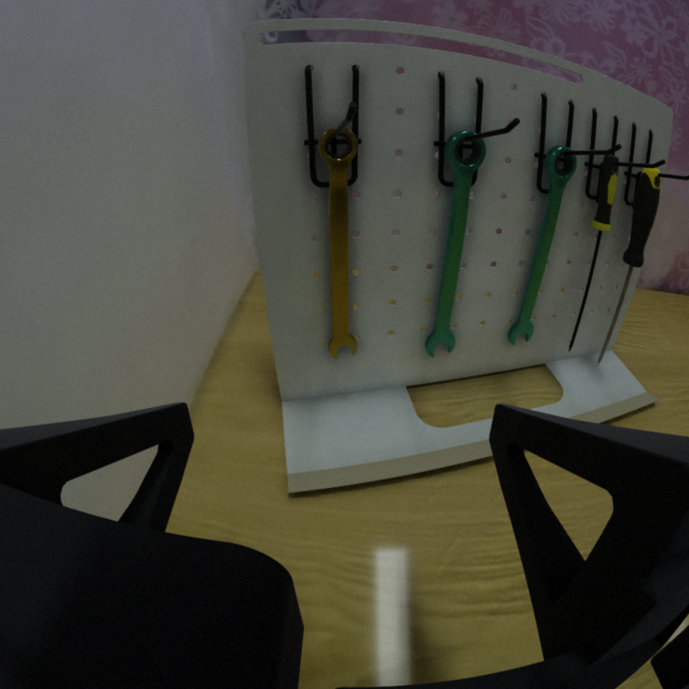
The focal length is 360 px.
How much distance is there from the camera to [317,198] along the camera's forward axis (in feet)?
0.674

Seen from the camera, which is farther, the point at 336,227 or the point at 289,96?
the point at 336,227

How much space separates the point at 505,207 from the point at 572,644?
0.247 m

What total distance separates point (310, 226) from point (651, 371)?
1.286ft

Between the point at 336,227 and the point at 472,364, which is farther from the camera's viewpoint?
the point at 472,364

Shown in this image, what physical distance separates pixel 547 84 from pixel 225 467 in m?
0.352

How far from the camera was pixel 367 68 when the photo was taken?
0.163m

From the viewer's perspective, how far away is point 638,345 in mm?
343

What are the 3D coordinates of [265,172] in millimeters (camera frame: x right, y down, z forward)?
(-46, -99, 191)

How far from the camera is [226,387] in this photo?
1.001 ft

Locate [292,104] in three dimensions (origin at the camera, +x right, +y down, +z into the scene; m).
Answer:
(-0.030, -0.132, 0.171)

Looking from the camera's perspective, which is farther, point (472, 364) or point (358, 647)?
point (472, 364)

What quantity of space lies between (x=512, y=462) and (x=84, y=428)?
110 mm

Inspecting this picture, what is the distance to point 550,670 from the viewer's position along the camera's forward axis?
43 mm

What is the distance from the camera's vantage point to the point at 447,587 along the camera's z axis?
178 millimetres

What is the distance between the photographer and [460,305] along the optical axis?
0.872ft

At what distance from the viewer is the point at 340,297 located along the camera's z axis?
238mm
